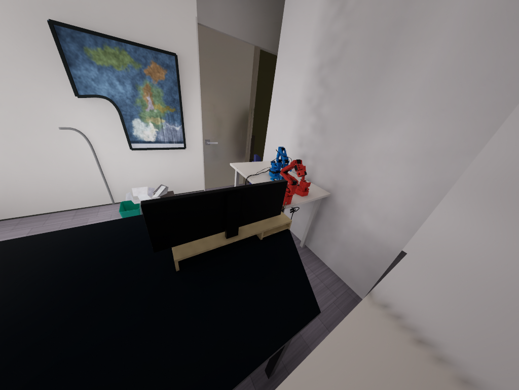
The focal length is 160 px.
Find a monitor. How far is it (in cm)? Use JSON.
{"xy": [200, 213], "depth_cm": 61.9}
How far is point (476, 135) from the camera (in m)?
0.760
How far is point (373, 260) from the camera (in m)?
1.250
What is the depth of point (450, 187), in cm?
85.4
